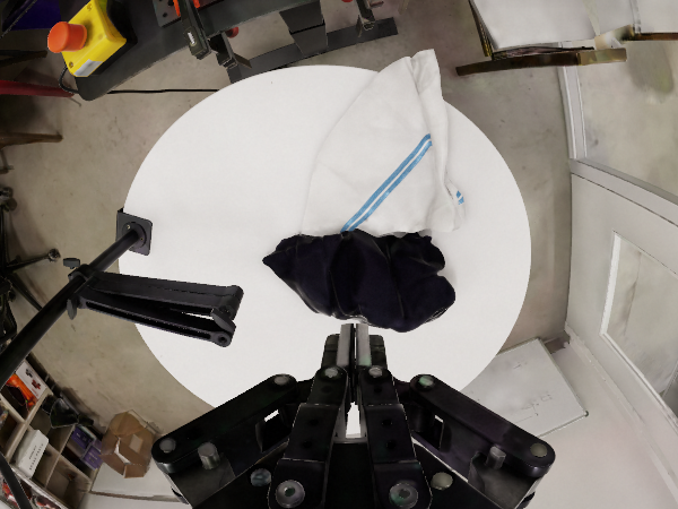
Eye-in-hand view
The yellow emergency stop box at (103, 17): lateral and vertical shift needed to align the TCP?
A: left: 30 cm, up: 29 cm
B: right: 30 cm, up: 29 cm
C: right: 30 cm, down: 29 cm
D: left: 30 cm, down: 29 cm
A
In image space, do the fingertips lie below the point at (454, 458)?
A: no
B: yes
A
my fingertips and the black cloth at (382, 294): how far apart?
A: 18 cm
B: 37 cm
B
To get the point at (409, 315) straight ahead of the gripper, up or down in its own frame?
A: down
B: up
A
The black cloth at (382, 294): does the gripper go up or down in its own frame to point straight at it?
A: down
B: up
A
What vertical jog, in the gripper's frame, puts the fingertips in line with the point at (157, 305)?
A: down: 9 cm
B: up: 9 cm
A
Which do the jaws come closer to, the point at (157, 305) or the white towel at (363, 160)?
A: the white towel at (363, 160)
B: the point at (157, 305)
B
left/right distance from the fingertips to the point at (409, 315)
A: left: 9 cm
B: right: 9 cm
B
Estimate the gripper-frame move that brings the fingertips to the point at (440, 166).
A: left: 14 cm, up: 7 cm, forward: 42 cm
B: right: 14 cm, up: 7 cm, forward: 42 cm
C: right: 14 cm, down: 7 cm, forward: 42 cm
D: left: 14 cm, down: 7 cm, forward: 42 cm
B
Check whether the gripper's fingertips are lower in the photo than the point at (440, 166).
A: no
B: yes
B
